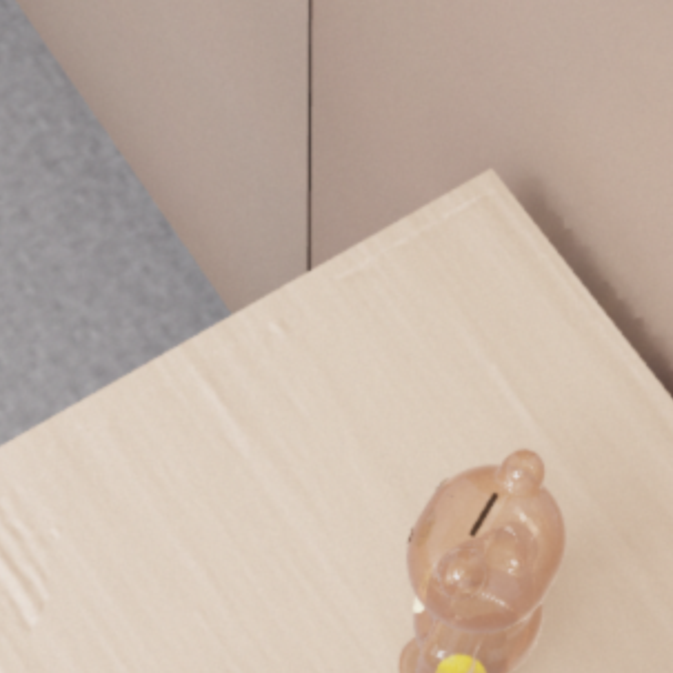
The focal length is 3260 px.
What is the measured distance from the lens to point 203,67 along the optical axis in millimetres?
2329

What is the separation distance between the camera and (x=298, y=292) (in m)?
1.770

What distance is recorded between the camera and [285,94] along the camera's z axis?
7.155 ft

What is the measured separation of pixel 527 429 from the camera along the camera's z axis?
1.732 meters

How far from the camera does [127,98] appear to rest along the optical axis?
8.421ft

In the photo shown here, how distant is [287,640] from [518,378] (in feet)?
0.639

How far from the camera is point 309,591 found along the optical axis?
5.536ft

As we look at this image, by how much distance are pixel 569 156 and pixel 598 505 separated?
0.636 feet

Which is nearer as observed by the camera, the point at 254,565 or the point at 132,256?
the point at 254,565

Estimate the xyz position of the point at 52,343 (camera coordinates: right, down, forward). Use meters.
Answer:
(-0.226, 0.005, 2.597)

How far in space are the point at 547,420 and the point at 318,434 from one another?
12.2 cm

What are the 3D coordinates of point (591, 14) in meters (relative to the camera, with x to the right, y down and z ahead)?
(0.129, -0.162, 1.640)

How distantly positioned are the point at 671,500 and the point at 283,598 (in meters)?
0.211

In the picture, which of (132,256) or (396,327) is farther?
(132,256)

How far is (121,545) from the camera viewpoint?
5.573 ft

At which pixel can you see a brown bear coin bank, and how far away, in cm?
(483, 527), 151.6 cm

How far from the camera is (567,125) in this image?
174.5 cm
